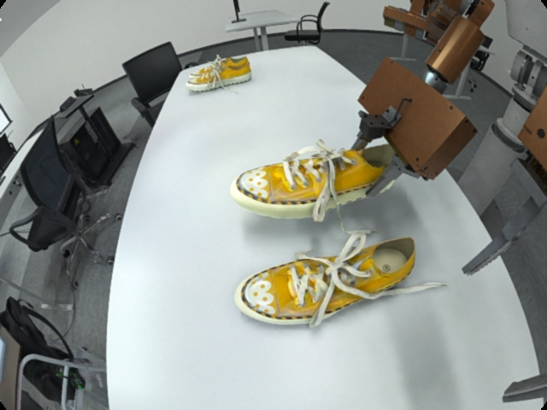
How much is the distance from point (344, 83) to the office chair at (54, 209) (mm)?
Straight-line distance, point (344, 83) to the office chair at (54, 209): 1474 mm.
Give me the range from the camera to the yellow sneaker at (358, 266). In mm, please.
The yellow sneaker at (358, 266) lies at roughly 253 mm from the camera.
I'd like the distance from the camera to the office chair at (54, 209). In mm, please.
The office chair at (54, 209) is at a depth of 842 mm.
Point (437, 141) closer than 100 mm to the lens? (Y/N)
N
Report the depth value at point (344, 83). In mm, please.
Point (344, 83) lies at roughly 681 mm from the camera.
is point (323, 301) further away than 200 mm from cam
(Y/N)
Y
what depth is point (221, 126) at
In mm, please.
In this image, the depth of point (221, 126) is roughly 582 mm.
